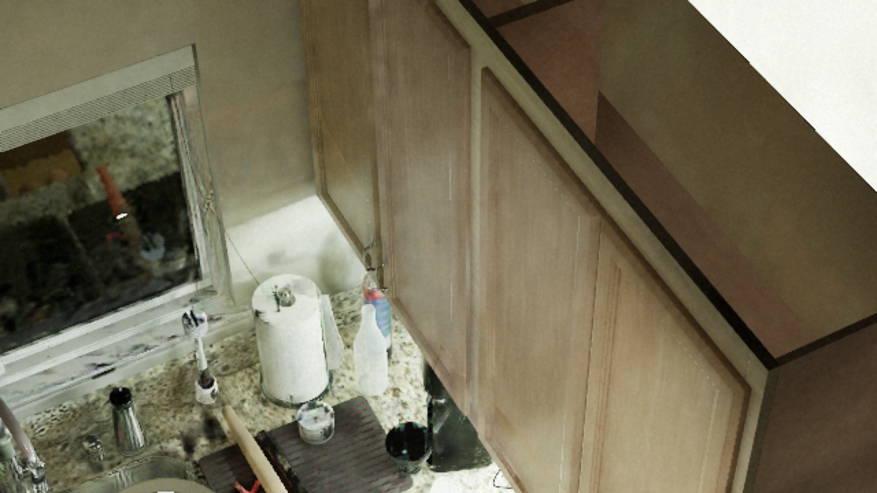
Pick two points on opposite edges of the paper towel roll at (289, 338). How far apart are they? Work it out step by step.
Actual span ≈ 19.4 cm
Edges: (257, 343), (338, 331)
Apparent span = sqrt((338 - 257)^2 + (343 - 331)^2) = 82 px
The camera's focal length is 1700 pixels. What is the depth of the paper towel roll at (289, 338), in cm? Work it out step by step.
Distance from the camera = focal length * actual span / apparent span = 1700 * 19.4 / 82 = 402.2 cm
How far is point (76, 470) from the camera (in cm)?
389.9
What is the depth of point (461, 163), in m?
2.852
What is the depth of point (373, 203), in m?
3.386
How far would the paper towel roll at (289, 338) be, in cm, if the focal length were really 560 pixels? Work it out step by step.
Distance from the camera = focal length * actual span / apparent span = 560 * 19.4 / 82 = 132.5 cm
